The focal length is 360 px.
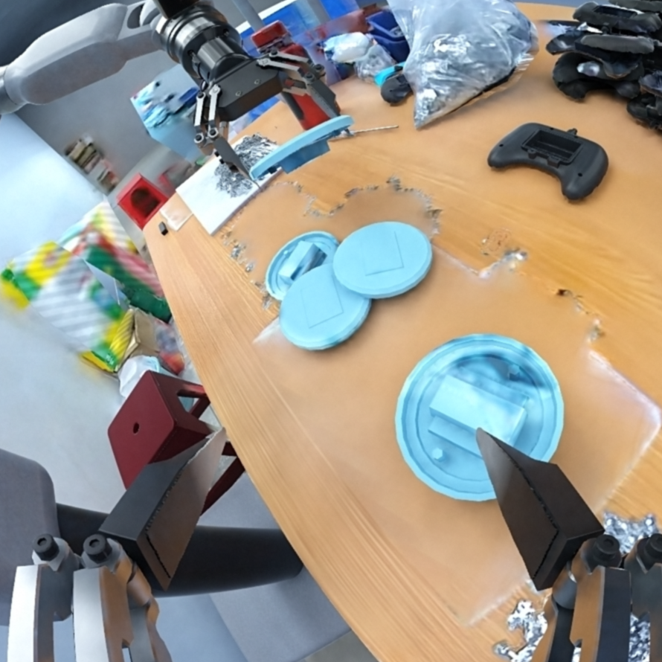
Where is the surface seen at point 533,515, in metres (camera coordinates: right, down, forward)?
(0.048, 0.044, 0.067)

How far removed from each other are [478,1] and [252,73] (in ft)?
1.052

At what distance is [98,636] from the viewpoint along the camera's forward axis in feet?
0.096

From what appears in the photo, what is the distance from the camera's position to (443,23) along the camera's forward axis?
316 mm

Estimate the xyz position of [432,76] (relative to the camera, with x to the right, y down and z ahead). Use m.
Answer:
(0.122, -0.318, 0.353)

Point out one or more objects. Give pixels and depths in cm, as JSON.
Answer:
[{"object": "black controller back shell", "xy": [541, 143], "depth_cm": 29.3}]

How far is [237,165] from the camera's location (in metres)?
0.259

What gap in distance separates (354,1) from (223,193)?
3.031ft

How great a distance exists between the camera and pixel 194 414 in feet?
3.882

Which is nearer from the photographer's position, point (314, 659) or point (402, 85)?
point (402, 85)

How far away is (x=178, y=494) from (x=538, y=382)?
0.170 m

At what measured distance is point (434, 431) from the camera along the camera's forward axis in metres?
0.174

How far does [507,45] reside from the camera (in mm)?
302

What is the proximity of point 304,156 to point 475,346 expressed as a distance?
0.171 meters

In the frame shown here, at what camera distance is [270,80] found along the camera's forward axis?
25.9 centimetres

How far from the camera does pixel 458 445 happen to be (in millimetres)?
167

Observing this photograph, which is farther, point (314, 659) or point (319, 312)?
point (314, 659)

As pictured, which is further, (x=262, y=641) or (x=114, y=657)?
(x=262, y=641)
